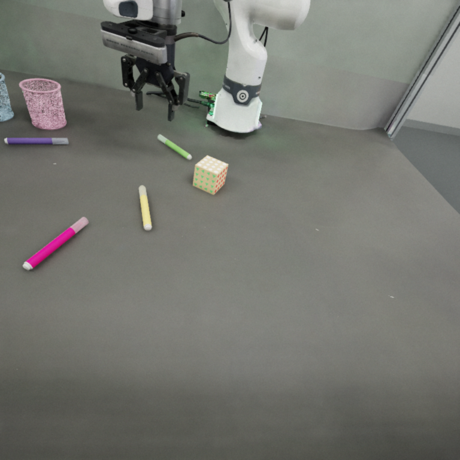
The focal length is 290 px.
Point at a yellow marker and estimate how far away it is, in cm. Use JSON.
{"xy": [144, 200], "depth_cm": 61.0}
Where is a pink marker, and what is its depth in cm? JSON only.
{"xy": [36, 258], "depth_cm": 46.2}
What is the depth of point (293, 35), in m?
0.976
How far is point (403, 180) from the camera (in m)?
0.950
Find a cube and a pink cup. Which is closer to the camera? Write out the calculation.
Cube: pixel (205, 179), depth ≈ 67.7 cm
Pink cup: pixel (51, 122), depth ≈ 78.4 cm
Depths: 67.7 < 78.4
Answer: cube
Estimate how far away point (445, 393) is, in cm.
44.4
